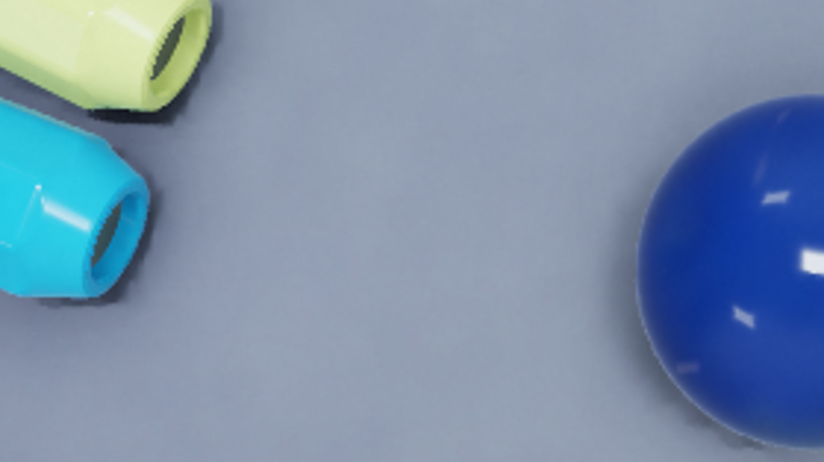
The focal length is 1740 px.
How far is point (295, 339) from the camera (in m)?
0.192
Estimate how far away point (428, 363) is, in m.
0.190
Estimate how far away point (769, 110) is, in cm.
16.3
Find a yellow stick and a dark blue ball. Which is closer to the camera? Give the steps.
Yellow stick: at (125, 33), depth ≈ 17.7 cm
Dark blue ball: at (801, 292), depth ≈ 15.2 cm
Depths: 15.2 < 17.7
Closer to the camera: dark blue ball
